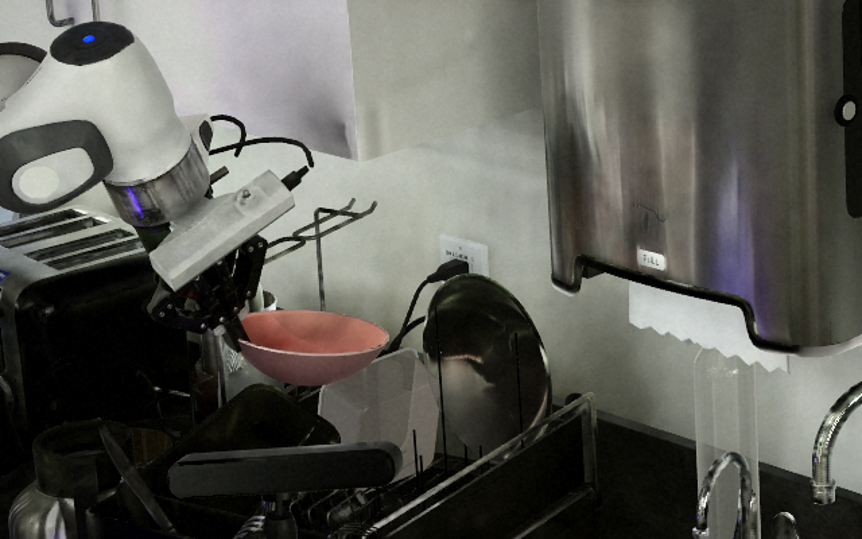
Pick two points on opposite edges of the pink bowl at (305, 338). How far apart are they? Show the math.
Actual size ≈ 12.9 cm
Edges: (238, 341), (378, 355)
Size in pixels = √((378 − 238)² + (355 − 341)²) = 141 px
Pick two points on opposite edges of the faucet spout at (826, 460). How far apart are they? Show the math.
Actual size ≈ 10.2 cm
Edges: (815, 503), (846, 391)
Size in pixels = √((846 − 815)² + (503 − 391)²) = 116 px
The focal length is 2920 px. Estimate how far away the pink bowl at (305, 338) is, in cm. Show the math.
Distance = focal length × actual size ÷ size in pixels = 2920 × 12.9 ÷ 141 = 267.1 cm
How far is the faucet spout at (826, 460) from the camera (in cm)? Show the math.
Distance = focal length × actual size ÷ size in pixels = 2920 × 10.2 ÷ 116 = 256.8 cm
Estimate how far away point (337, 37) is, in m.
2.652
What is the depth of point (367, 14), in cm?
264.7
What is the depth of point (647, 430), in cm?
296.0
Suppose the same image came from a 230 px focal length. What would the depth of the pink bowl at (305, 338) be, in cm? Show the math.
Distance = focal length × actual size ÷ size in pixels = 230 × 12.9 ÷ 141 = 21.0 cm
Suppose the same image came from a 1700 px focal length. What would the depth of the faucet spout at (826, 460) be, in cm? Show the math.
Distance = focal length × actual size ÷ size in pixels = 1700 × 10.2 ÷ 116 = 149.5 cm
